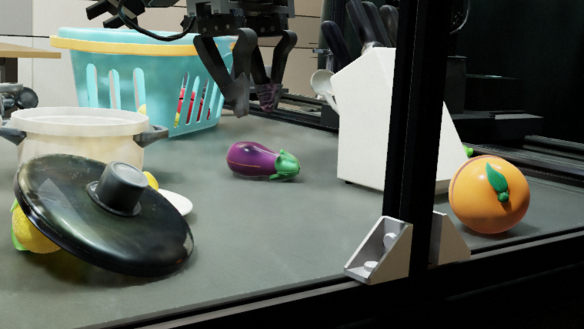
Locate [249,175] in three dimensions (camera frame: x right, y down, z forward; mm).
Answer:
(-40, 10, 722)

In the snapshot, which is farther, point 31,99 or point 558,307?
point 31,99

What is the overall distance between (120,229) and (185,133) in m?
0.56

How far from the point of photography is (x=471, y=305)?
17.49 inches

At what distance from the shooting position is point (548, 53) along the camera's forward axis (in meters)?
1.04

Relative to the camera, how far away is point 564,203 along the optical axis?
2.308 ft

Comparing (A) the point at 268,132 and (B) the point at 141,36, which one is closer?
(B) the point at 141,36

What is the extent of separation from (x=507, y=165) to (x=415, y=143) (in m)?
0.19

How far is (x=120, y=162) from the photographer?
45.4 cm

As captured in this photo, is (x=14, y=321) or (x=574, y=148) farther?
(x=574, y=148)

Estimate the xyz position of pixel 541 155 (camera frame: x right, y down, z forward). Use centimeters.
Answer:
(33.0, -1.2, 100.6)

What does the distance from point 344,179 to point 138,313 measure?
1.221 ft

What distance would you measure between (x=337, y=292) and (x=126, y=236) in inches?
5.06

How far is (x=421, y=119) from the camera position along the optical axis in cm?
39.1

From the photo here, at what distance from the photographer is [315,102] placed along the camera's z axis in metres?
1.39

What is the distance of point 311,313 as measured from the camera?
37.5cm

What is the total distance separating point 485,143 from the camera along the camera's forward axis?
3.523 feet

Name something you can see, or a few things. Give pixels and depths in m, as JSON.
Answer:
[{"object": "toy knife", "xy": [332, 38], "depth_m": 0.734}, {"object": "black round pot lid", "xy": [148, 226], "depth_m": 0.448}, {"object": "orange", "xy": [498, 192], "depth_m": 0.551}, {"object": "purple eggplant", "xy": [257, 161], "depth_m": 0.712}]
